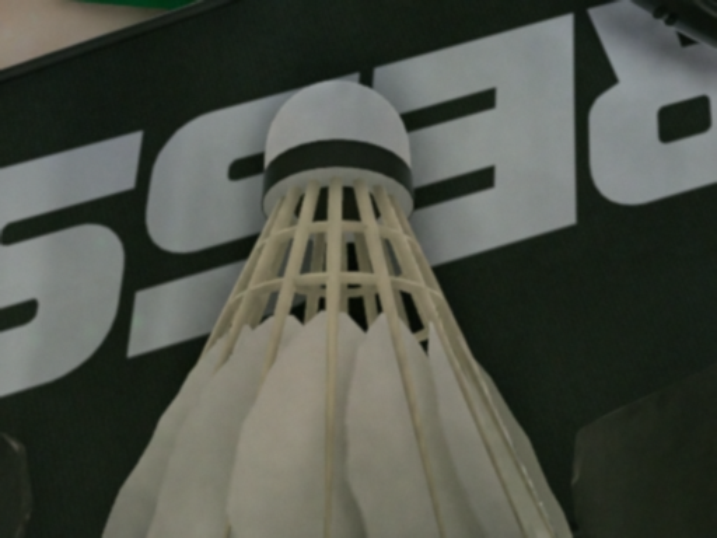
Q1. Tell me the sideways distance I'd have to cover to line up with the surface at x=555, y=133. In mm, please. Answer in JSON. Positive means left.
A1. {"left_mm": -49}

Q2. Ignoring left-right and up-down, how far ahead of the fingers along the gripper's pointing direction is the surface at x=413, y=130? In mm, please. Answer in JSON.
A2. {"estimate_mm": 62}

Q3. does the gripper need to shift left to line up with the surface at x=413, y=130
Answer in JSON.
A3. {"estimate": false}

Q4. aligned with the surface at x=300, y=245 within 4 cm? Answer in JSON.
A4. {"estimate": true}

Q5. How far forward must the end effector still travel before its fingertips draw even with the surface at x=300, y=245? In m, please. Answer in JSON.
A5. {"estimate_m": 0.016}

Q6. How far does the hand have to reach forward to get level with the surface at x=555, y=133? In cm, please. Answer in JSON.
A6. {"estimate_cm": 6.2}

